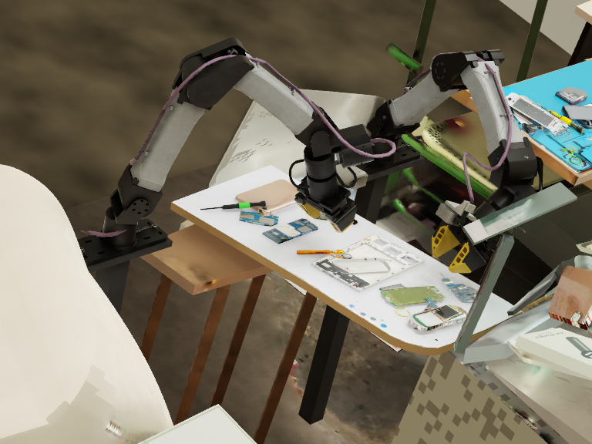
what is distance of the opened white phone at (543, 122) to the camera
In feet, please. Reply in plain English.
Along the camera's viewing axis, the opened white phone at (543, 122) is 13.2 feet out.
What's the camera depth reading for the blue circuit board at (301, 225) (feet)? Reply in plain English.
The blue circuit board at (301, 225) lies at roughly 11.7 feet from the camera.
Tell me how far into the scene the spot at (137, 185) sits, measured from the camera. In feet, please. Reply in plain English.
The spot at (137, 185) appears at a camera distance of 10.6 feet.
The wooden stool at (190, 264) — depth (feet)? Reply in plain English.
The camera sees the wooden stool at (190, 264) at a depth of 11.3 feet.
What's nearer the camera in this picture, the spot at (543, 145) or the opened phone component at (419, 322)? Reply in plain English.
Of the spot at (543, 145) and the opened phone component at (419, 322), the one in front from the camera's view is the opened phone component at (419, 322).
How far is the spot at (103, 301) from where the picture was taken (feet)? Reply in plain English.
The estimated depth of the spot at (103, 301) from the camera is 10.2 feet.
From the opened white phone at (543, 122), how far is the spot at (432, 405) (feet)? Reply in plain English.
Measured in 3D, the distance from the opened white phone at (543, 122) to the spot at (432, 405) is 3.0 feet.
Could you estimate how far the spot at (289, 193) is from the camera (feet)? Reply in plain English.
In this image, the depth of the spot at (289, 193) is roughly 12.0 feet.
